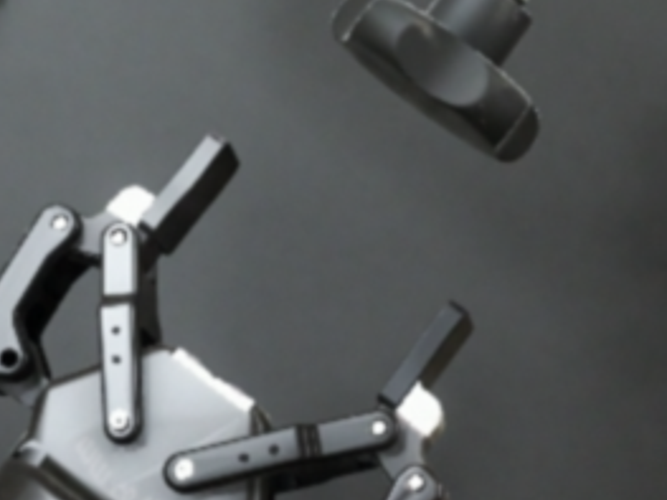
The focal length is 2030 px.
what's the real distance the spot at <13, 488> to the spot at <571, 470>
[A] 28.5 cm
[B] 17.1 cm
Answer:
A
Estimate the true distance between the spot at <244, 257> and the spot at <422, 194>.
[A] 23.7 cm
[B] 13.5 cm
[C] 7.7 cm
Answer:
C
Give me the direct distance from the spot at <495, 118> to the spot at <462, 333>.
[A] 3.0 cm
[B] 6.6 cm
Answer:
B
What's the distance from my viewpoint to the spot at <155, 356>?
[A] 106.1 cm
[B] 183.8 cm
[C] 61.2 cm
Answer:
C
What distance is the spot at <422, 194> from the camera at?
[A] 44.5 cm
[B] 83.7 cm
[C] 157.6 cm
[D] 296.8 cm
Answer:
B
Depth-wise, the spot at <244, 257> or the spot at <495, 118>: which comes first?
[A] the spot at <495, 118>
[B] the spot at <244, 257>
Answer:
A
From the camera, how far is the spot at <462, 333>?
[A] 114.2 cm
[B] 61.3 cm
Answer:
B
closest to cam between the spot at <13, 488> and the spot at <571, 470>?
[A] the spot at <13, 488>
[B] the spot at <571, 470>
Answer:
A
